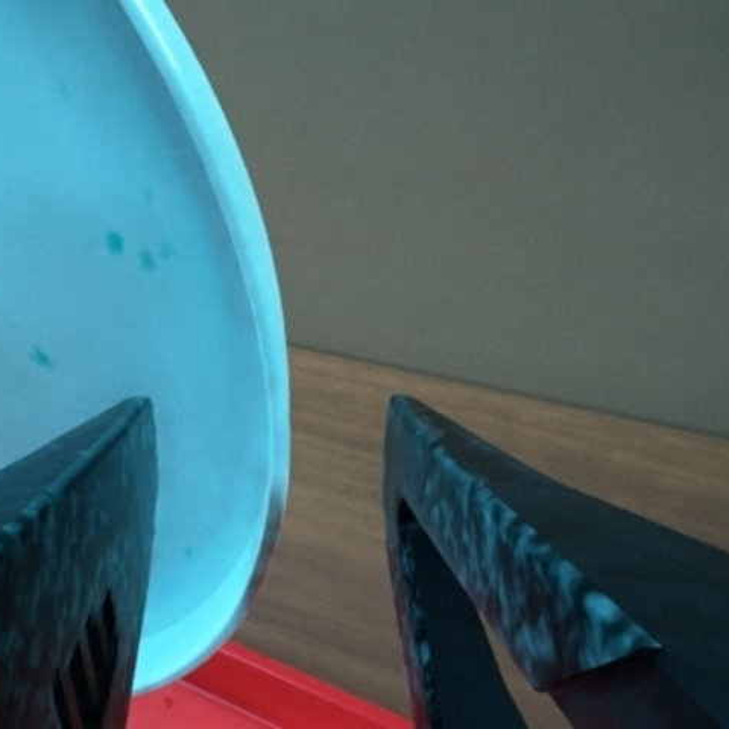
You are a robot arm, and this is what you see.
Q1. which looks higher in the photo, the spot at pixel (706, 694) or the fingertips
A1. The fingertips.

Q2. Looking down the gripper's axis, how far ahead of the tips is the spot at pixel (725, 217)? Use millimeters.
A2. 281 mm.

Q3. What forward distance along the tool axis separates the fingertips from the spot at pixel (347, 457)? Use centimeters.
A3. 25 cm.

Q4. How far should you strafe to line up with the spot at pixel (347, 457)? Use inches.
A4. Right: 2 in.

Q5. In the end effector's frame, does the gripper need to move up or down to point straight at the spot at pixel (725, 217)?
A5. Down.

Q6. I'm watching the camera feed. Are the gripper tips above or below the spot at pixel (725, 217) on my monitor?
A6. Below.

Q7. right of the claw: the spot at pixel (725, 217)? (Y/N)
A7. Y.

